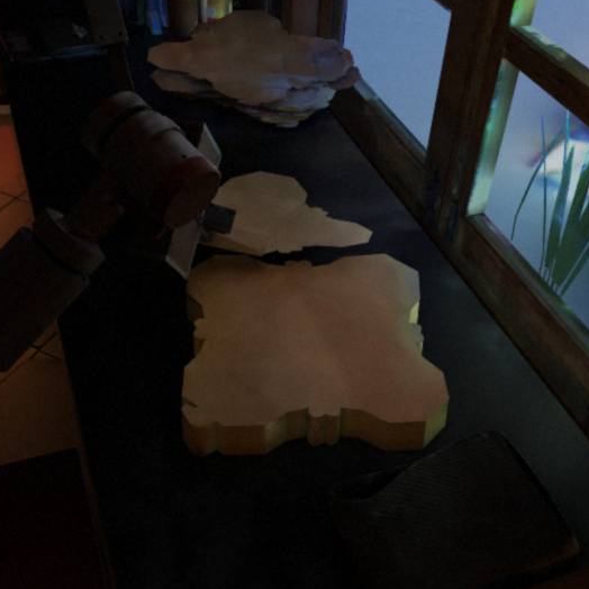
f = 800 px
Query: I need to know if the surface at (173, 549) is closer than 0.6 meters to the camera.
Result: No.
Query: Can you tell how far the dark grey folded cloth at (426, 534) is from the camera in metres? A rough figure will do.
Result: 0.8 meters.
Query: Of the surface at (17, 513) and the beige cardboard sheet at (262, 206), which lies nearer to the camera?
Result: The beige cardboard sheet at (262, 206).
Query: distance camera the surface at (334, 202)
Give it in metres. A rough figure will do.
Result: 1.3 meters.
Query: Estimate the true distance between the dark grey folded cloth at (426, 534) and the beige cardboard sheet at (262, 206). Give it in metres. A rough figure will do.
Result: 0.6 meters.
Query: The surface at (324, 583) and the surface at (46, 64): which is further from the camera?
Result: The surface at (46, 64).
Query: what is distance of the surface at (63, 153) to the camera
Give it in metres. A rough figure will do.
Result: 1.3 meters.
